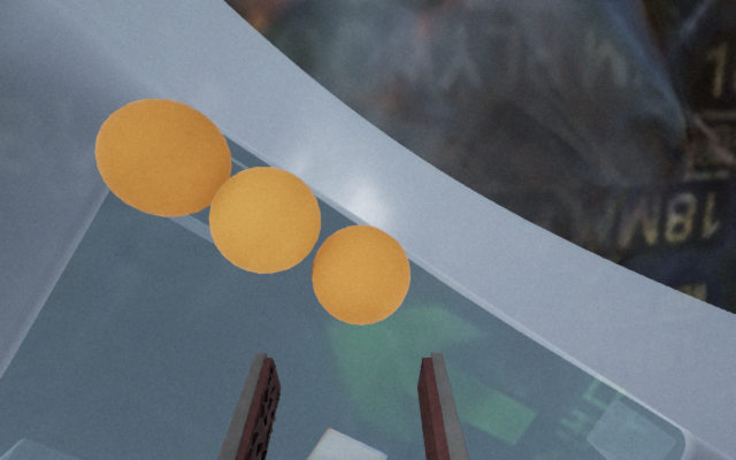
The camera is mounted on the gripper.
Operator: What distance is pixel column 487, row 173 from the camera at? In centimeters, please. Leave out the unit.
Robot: 17.6
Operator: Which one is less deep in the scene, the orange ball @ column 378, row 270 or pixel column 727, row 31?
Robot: orange ball @ column 378, row 270
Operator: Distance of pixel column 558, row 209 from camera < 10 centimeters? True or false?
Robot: False
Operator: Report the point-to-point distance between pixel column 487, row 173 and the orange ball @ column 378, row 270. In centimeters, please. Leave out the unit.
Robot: 9.8
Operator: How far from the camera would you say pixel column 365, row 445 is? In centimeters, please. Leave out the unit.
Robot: 16.5
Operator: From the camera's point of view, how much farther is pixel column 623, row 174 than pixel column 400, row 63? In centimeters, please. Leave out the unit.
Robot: 3.1
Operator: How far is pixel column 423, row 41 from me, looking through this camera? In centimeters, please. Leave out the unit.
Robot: 15.9
